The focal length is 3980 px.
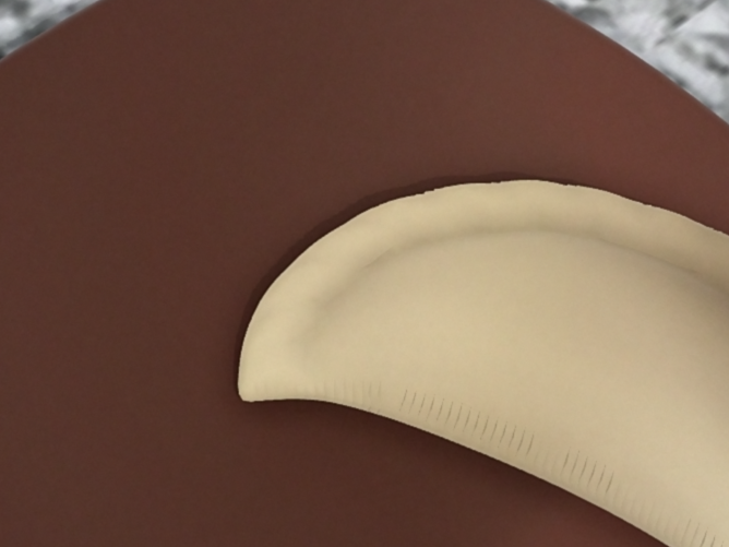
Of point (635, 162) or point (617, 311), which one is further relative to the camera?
point (635, 162)

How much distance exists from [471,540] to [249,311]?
4.9 centimetres

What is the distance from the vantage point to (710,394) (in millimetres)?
525

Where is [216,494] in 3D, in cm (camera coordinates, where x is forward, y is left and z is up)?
(54.1, 2.0, -3.0)

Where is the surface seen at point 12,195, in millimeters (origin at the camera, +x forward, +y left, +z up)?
(571, 51, 11)

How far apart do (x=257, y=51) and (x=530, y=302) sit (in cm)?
7.7

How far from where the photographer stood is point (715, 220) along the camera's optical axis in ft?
1.874

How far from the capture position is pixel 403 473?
54.3 cm

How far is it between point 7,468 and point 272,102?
7.4 cm

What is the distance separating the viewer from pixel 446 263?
540 mm

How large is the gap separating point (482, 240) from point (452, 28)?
0.056 metres

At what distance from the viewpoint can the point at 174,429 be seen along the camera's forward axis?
1.794 feet

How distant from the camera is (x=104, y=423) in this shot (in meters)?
0.547

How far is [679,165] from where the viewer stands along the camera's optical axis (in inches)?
22.72

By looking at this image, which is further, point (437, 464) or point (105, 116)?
point (105, 116)

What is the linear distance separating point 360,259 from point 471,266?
0.019 metres

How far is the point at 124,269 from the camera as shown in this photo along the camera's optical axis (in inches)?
22.17

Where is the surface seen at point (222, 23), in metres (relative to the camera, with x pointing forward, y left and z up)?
(0.591, 0.021, 0.037)

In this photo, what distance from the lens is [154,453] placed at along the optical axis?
0.544 meters
